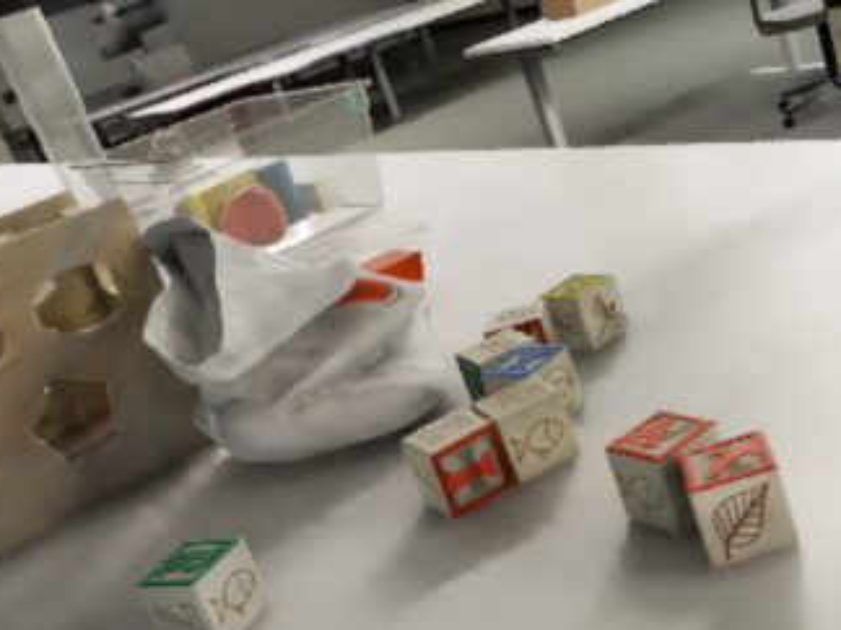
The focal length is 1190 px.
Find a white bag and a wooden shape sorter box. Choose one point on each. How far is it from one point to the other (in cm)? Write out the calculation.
White bag: pixel (312, 361), depth ≈ 57.4 cm
Wooden shape sorter box: pixel (14, 353), depth ≈ 58.9 cm
Offset across the image ≈ 15.1 cm
Depth offset = 58.9 - 57.4 = 1.5 cm
Total distance = sqrt(offset across the image^2 + depth offset^2) = sqrt(15.1^2 + 1.5^2) = 15.2 cm
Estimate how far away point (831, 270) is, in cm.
60.8
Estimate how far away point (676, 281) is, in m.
0.667
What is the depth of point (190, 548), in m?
0.460
